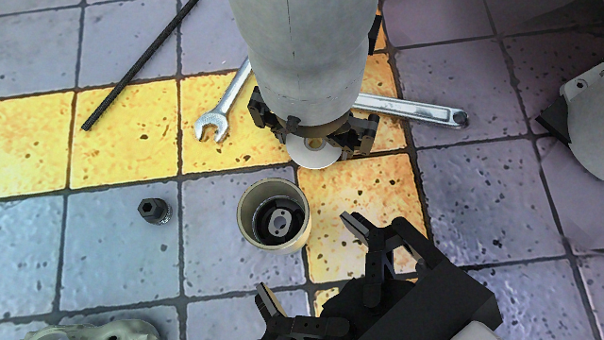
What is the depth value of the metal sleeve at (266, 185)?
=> Approx. 35.6 cm
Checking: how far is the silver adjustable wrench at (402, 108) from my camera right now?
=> Approx. 48.0 cm
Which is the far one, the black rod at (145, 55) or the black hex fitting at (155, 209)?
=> The black rod
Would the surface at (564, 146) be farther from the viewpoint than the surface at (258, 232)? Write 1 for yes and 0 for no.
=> 1
